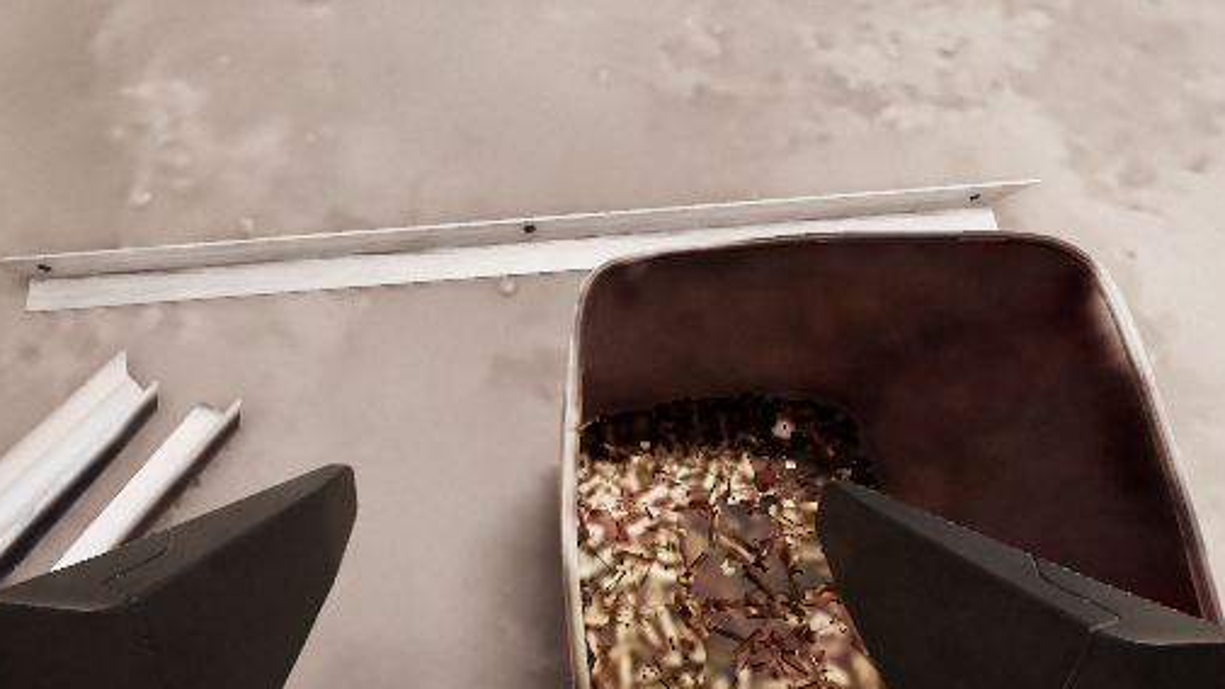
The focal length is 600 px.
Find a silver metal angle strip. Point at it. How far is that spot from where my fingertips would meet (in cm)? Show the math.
Where the fingertips would meet: at (587, 500), depth: about 11.2 cm
Silver metal angle strip: at (876, 212), depth: about 30.1 cm
Ahead = object depth - fingertip depth = 30.1 - 11.2 = 18.9 cm
Right of the fingertips: about 15.6 cm
Down from the fingertips: about -12.4 cm
Straight-line distance = sqrt(ahead^2 + right^2 + down^2) = sqrt(18.9^2 + 15.6^2 + (-12.4)^2) = 27.5 cm
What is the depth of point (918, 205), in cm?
29.8
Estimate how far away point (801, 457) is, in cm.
21.1
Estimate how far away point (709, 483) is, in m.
0.208
